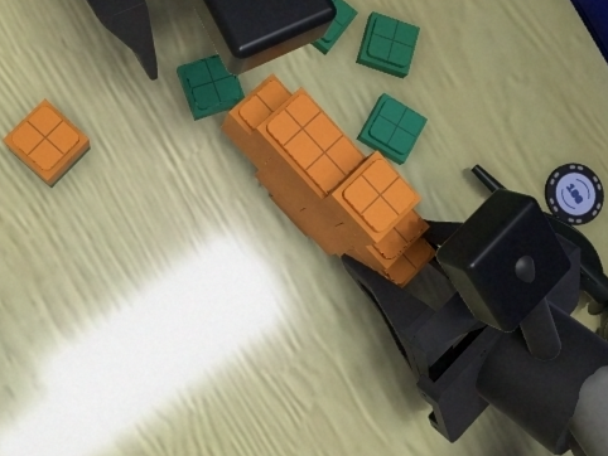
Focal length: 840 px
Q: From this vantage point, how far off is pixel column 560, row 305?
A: 0.431 m
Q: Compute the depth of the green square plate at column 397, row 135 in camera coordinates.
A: 0.506 m
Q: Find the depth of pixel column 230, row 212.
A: 0.494 m
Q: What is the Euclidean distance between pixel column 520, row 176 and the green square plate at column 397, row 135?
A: 0.089 m
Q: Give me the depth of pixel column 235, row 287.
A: 0.491 m
